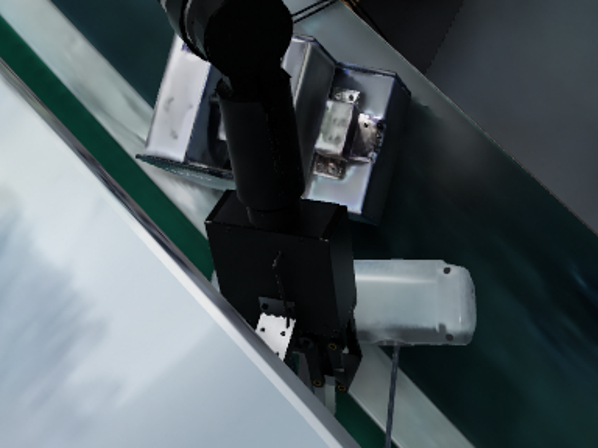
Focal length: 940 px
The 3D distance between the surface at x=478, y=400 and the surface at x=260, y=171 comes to 330 mm.
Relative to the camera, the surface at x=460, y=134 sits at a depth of 845 mm.
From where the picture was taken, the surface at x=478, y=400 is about 809 mm away.
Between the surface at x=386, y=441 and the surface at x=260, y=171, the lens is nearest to the surface at x=260, y=171.
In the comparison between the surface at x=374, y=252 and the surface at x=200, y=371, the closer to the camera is the surface at x=200, y=371.
